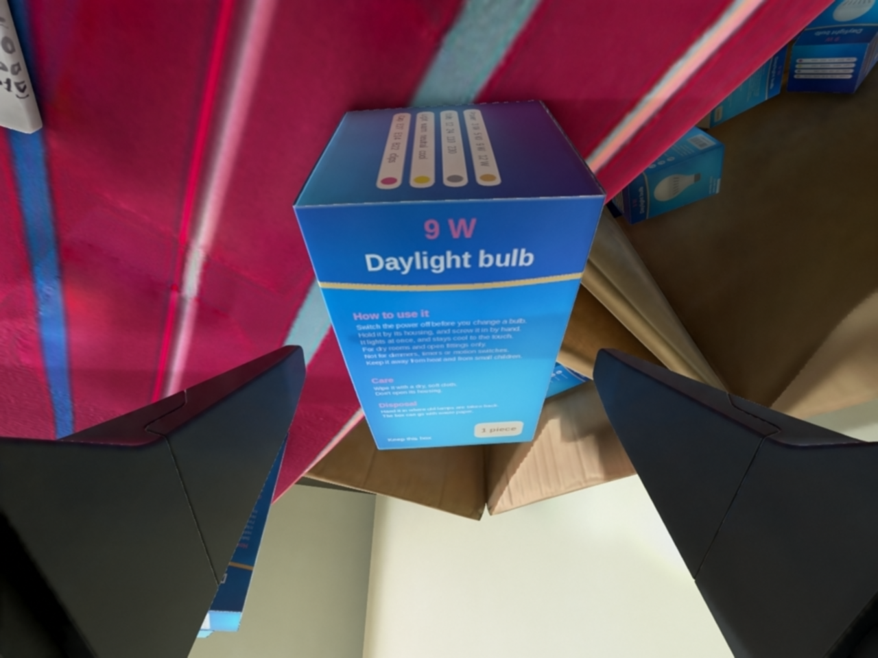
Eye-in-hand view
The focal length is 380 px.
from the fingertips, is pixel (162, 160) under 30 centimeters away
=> yes
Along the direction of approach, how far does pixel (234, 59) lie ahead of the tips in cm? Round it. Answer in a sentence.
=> The axial distance from the jaws to pixel (234, 59) is 5 centimeters.
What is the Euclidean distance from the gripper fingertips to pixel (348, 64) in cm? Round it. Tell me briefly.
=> Measured from the fingertips, pixel (348, 64) is 10 centimeters away.
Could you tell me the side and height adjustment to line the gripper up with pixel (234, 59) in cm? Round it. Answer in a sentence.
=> In the plane perpendicular to the gripper's axis, the tool must move to align with pixel (234, 59) by 7 centimeters to the left and 8 centimeters up.
